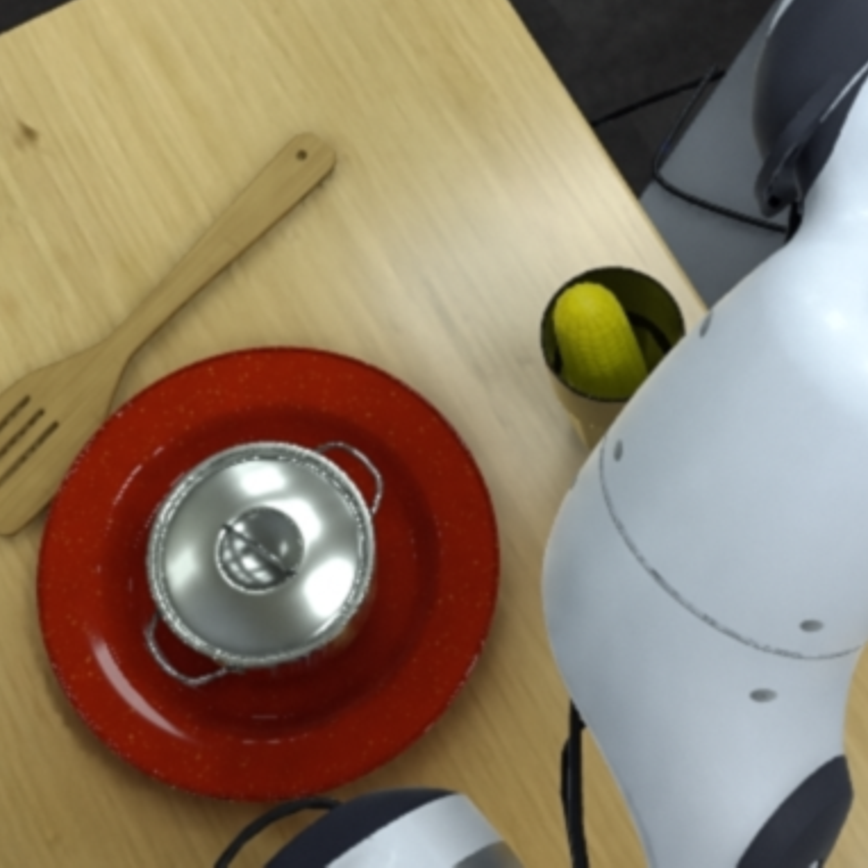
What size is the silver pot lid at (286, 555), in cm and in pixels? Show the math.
True size ≈ 12.2 cm
Edge pixels: (147, 555), (374, 555)
Apparent size = 374 − 147 = 227 px
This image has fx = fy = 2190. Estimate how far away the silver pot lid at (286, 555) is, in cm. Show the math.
Distance = focal length × true size / apparent size = 2190 × 12.2 / 227 = 117.7 cm
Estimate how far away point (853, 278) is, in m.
0.663
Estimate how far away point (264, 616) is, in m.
1.152
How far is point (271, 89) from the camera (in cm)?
135.4
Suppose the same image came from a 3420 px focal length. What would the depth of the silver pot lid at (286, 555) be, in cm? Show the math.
Distance = focal length × true size / apparent size = 3420 × 12.2 / 227 = 183.8 cm
